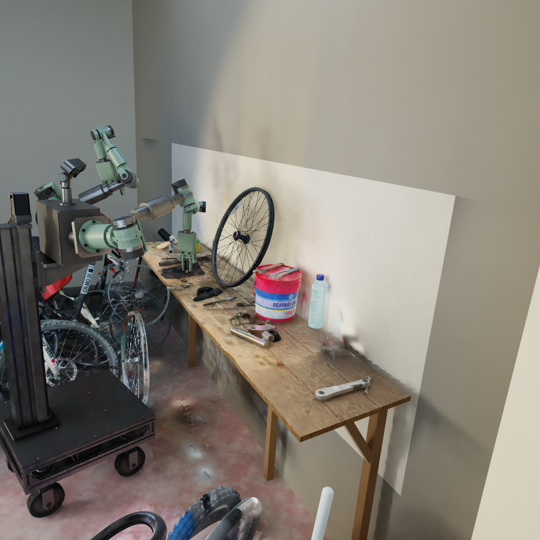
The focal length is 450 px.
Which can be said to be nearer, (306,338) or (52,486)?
(306,338)

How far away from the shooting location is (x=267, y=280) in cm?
180.4

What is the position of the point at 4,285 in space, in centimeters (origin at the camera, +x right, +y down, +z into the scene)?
(-104.1, 6.2, 178.0)

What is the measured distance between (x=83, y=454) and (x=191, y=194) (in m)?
1.24

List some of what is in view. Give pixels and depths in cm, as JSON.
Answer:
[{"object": "water bottle", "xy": [317, 313], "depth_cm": 180.2}, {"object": "red grease tub", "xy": [278, 302], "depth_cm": 183.0}, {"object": "black tyre", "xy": [139, 516], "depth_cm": 176.3}, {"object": "black bicycle wheel", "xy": [234, 206], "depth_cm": 240.8}]

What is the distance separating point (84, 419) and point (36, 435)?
0.20 meters

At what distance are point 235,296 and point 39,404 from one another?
3.186ft

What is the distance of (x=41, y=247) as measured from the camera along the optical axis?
6.514 ft

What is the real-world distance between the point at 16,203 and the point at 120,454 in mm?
1271

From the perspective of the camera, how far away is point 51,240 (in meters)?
1.86

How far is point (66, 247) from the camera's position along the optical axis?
180.8cm

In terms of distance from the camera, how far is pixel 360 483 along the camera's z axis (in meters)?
1.56

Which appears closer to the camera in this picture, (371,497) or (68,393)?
(371,497)

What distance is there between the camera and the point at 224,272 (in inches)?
97.13

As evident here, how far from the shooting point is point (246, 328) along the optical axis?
1.79 m

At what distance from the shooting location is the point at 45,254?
1.95 meters

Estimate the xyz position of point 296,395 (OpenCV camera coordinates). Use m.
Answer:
(0.082, 0.379, 1.352)

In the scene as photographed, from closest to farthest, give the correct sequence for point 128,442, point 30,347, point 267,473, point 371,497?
point 371,497, point 30,347, point 128,442, point 267,473
